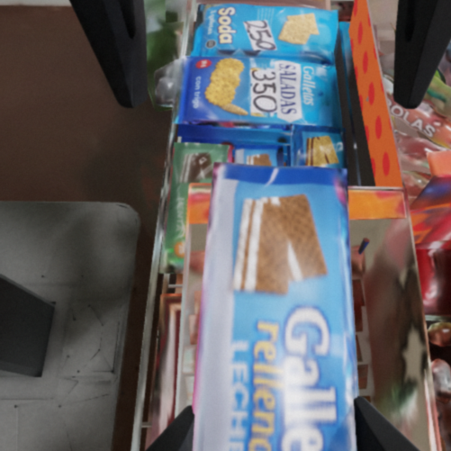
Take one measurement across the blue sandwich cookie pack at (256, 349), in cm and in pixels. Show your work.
True span ≈ 3.9 cm
Opposite edges: (197, 349), (356, 349)
Span in the image = 356 - 197 = 159 px
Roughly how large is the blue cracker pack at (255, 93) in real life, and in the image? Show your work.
True span ≈ 12.8 cm
Opposite edges: (176, 89), (339, 99)
Span in the image = sqrt((339 - 176)^2 + (99 - 89)^2) = 163 px
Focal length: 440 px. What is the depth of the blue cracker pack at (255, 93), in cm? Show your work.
Distance from the camera = focal length * true span / span in the image = 440 * 12.8 / 163 = 34.6 cm
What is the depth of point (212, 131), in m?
0.342
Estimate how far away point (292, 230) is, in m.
0.112
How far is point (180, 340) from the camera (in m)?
0.177
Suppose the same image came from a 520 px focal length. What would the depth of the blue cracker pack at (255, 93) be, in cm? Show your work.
Distance from the camera = focal length * true span / span in the image = 520 * 12.8 / 163 = 40.8 cm
